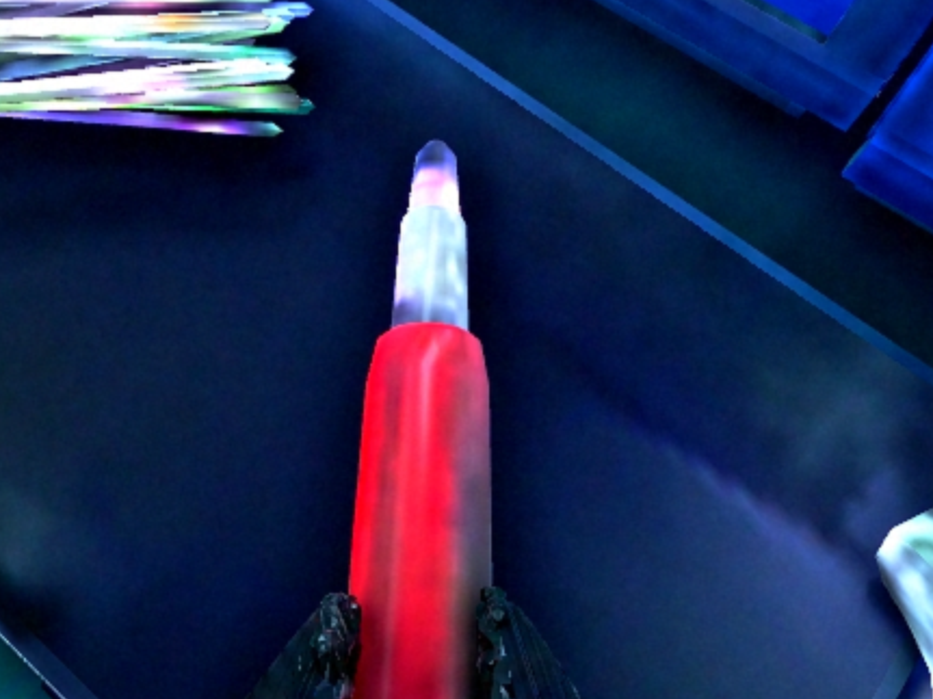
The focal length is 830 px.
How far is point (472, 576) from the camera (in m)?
0.090
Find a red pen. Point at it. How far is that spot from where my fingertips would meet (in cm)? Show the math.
Where the fingertips would meet: at (419, 640), depth ≈ 9.4 cm
Red pen: at (405, 611), depth ≈ 8.6 cm
Forward = object depth − fingertip depth = 8.6 − 9.4 = -0.8 cm
Right of the fingertips ≈ -0.1 cm
Down from the fingertips ≈ -0.7 cm
Straight-line distance = √(forward² + right² + down²) = √((-0.8)² + (-0.1)² + (-0.7)²) = 1.1 cm
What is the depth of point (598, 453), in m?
0.109
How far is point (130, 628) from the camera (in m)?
0.100
